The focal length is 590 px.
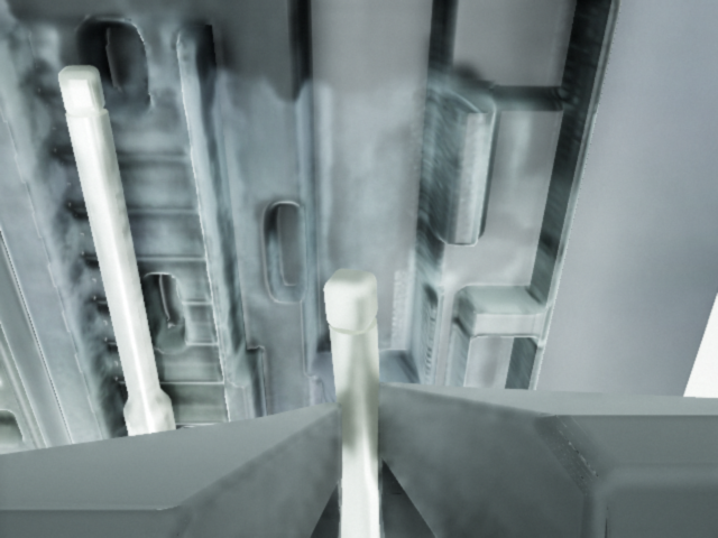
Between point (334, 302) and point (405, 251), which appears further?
point (405, 251)

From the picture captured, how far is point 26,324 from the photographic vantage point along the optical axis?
12.8 cm

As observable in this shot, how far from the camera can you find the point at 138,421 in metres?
0.14

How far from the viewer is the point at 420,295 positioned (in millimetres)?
139

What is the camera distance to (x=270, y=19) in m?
0.11

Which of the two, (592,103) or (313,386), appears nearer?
(592,103)

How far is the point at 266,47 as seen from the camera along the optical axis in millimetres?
109

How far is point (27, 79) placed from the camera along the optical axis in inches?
4.24

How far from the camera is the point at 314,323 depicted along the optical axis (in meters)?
0.15

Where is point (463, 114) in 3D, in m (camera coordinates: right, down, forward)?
(0.019, -0.028, 0.105)

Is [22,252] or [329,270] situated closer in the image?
[22,252]

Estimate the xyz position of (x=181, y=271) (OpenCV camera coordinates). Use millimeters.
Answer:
(-40, 1, 133)

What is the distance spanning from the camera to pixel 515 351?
0.472 feet

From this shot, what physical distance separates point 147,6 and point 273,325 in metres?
0.07

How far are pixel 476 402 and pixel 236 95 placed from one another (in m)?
0.10

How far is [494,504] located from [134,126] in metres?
0.11

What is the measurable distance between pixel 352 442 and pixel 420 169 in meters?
0.06
